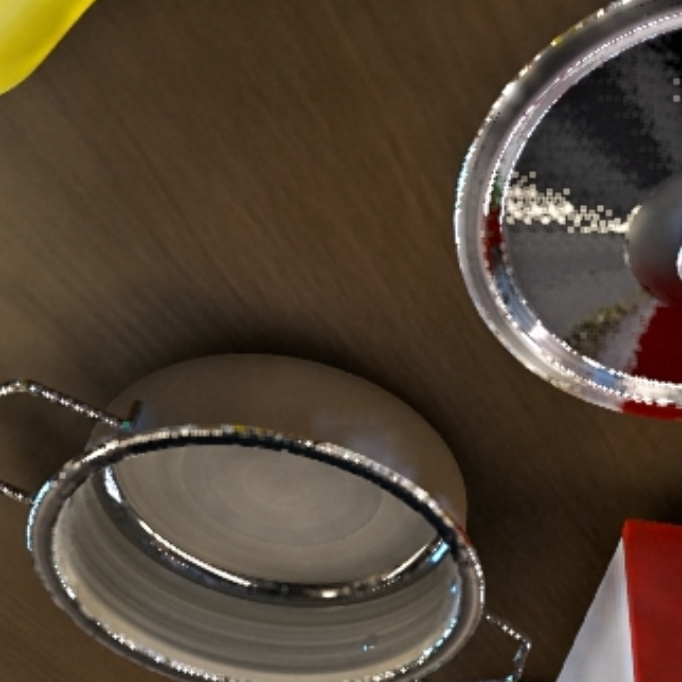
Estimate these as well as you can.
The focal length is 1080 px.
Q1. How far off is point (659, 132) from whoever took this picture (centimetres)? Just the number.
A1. 18.3

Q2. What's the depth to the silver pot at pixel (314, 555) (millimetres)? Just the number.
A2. 279

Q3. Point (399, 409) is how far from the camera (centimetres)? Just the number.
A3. 23.0

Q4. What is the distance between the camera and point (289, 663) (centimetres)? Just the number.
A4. 27.4

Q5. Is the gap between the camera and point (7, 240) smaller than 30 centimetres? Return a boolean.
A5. True

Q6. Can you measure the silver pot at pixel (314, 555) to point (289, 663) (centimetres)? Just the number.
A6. 2.8

